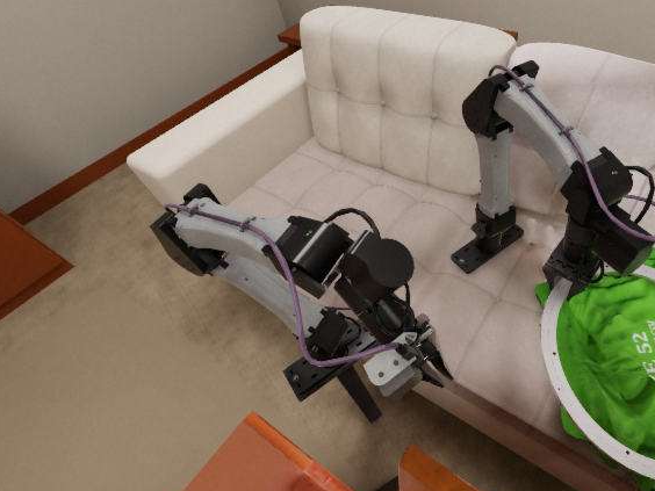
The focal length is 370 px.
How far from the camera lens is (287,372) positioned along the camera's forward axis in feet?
2.707

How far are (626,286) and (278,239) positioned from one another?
2.253 ft

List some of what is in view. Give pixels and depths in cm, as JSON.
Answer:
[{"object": "circular frame ring", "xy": [558, 383], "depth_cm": 53.4}]

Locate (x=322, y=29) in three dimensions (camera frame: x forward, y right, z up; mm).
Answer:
(1105, 13, 602)

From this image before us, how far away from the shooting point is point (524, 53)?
76.7cm

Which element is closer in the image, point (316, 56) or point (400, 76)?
point (400, 76)

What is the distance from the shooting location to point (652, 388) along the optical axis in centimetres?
53.8

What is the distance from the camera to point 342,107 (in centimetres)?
118.6

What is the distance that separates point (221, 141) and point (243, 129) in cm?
7.7

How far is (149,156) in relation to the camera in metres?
1.170

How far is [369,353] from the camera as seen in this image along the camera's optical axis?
0.351 meters

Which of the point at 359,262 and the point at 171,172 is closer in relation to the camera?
the point at 359,262

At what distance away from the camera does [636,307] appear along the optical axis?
62.6 cm

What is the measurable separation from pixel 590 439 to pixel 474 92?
0.592 metres

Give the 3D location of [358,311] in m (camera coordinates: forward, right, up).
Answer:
(0.467, 0.047, -0.084)

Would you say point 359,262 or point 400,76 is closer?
point 359,262

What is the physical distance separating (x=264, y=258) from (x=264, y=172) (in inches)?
34.56

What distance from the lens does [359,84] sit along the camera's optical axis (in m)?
1.079
